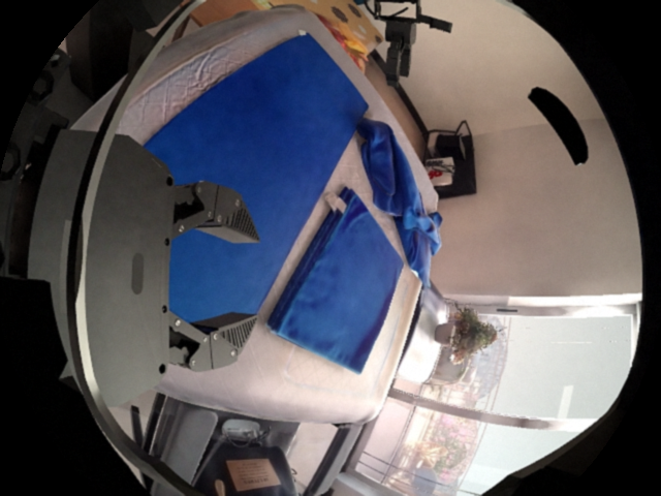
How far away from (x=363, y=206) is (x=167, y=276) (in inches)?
18.90

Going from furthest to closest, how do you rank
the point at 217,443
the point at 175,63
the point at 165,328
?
the point at 217,443 → the point at 175,63 → the point at 165,328

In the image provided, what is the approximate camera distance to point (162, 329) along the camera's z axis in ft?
0.212

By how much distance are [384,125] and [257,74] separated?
376mm

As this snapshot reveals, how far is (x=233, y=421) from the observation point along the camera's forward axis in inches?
19.68

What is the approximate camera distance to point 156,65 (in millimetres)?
214

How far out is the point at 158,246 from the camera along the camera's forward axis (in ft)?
0.215

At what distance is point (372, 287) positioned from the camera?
53.9cm

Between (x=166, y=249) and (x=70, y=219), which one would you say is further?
(x=166, y=249)

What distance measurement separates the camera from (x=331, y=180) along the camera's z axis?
483mm

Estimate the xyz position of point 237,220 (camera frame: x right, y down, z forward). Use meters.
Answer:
(-0.067, -0.020, 0.157)

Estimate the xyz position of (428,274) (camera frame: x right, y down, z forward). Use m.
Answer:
(0.351, 0.095, 0.786)

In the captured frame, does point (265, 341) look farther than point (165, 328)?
Yes

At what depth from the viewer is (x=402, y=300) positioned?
678 mm

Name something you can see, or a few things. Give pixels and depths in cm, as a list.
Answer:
- folded blue towel (364,269): 51.9 cm
- crumpled blue towel (425,230): 67.2 cm
- yellow cloth (353,40): 94.5 cm
- potted plant (470,328): 77.4 cm

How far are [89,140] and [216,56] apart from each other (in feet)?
1.396

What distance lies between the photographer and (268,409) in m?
0.348

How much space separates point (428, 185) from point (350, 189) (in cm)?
52.2
